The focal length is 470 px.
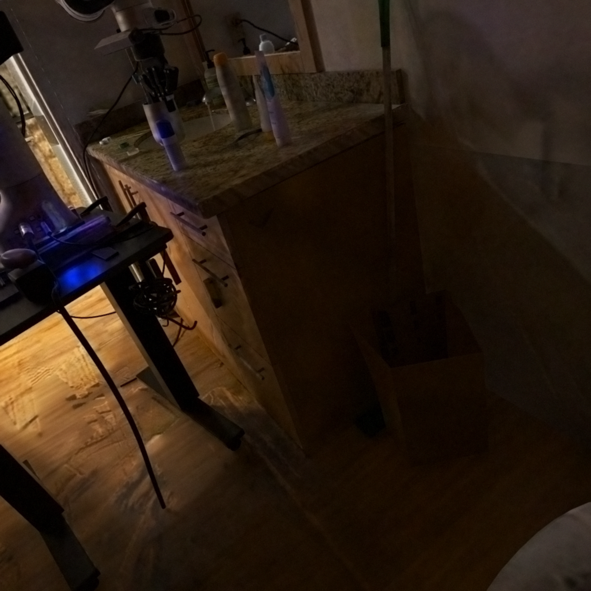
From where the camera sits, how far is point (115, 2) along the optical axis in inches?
40.05

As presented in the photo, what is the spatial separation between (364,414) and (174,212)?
0.82 m

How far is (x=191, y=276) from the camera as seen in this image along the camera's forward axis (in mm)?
1477

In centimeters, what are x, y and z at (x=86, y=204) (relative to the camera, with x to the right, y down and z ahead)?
(-93.3, -40.6, 208.1)

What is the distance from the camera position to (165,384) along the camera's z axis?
5.034ft

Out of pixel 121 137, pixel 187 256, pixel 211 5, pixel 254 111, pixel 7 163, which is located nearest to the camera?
pixel 7 163

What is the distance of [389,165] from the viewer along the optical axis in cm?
111.6

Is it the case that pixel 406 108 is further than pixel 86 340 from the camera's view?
Yes

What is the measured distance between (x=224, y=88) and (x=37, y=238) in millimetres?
617

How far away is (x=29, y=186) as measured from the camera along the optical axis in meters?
1.11

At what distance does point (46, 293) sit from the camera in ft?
3.40

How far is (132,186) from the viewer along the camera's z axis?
156.5 centimetres

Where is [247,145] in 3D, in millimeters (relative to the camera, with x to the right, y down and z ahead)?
(-120, -375, 1170)

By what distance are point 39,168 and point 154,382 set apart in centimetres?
90.0

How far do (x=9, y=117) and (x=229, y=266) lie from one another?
23.22 inches

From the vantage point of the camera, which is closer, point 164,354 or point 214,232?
point 214,232

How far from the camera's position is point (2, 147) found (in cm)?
105.0
